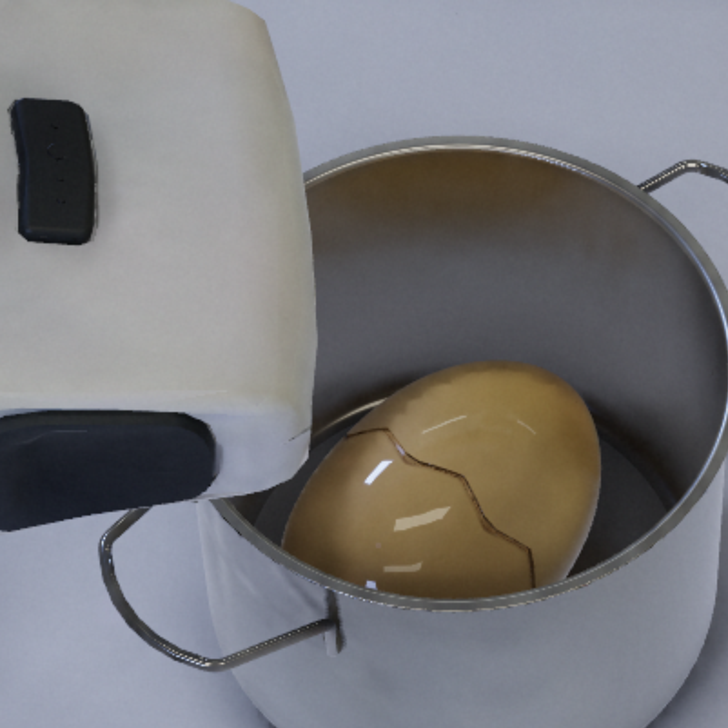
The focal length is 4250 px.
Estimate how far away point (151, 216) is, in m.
0.51
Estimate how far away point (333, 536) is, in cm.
71.0
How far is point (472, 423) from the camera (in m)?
0.71
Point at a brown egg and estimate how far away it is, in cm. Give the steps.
Position in the image: (511, 452)
Edges: (418, 379), (593, 519)
Span in the image = √((593 − 418)² + (519 − 379)²) = 224 px
Real span ≈ 3.8 cm
Depth = focal length × real span / span in the image = 4250 × 3.8 / 224 = 72.1 cm
